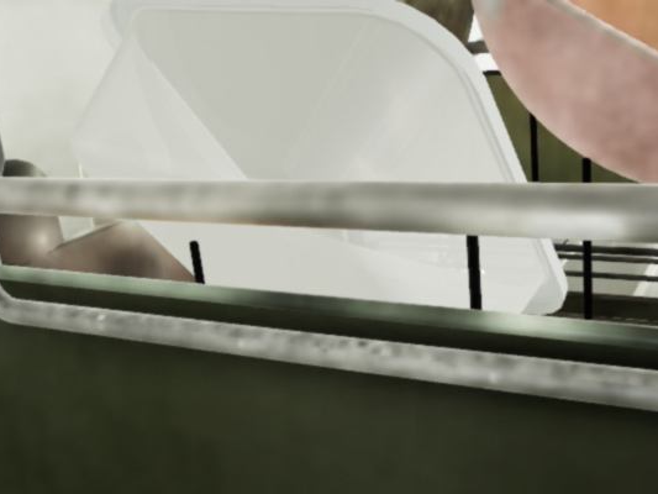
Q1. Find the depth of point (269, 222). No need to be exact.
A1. 10cm

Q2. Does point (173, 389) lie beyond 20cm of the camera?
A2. No

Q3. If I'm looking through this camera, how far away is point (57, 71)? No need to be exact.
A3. 35cm

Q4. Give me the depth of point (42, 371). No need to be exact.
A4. 13cm

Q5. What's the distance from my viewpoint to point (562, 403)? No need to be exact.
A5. 9cm

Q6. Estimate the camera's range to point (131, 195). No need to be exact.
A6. 11cm

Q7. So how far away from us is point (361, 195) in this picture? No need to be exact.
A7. 9cm

